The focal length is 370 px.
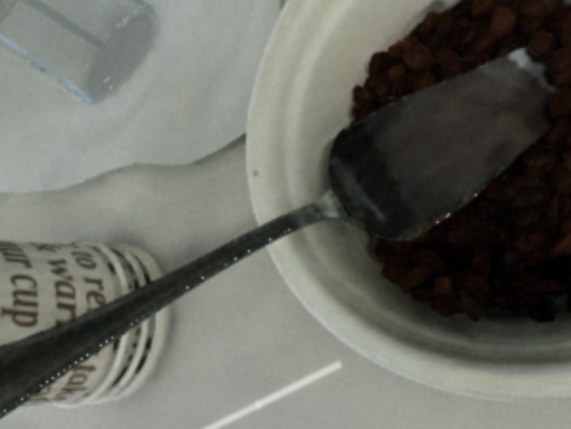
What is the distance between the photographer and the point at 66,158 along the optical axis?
0.947 feet

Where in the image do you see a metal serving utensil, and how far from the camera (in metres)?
(410, 168), 0.119 metres

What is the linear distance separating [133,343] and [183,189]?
8.8 centimetres

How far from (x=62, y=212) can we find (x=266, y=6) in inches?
7.82

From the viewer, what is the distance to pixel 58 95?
318mm

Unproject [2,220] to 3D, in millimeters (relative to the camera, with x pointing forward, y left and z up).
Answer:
(345, 208, -11)

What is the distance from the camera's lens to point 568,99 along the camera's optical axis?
103mm

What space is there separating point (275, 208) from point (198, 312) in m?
0.110

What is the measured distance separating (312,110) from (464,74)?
0.055 m

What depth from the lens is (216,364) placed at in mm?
191

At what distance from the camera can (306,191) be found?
0.130m

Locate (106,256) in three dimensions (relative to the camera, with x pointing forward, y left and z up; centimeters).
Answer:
(21.6, 8.6, -2.6)

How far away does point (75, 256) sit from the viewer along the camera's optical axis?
20.4 centimetres

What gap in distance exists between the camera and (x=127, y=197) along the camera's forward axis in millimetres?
262

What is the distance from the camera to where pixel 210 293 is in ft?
0.670
